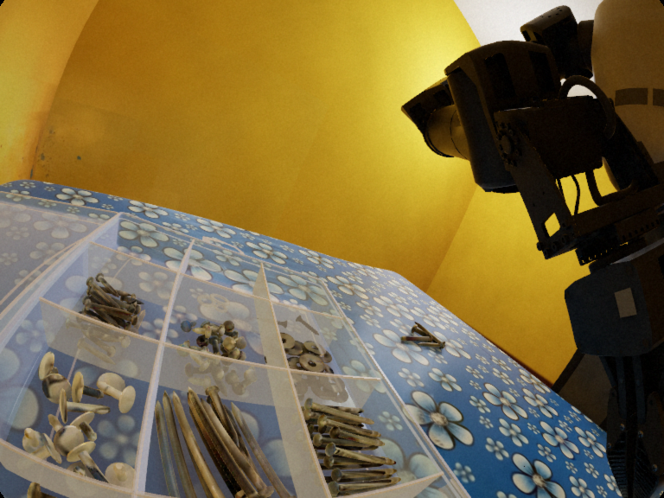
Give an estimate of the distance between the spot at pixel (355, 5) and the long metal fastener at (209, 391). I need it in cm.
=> Around 181.2 cm
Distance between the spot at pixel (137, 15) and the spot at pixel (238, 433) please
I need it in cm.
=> Around 139.1 cm
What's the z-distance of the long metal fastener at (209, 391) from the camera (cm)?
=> Around 10.7 cm
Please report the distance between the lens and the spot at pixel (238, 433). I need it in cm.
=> Around 10.0 cm
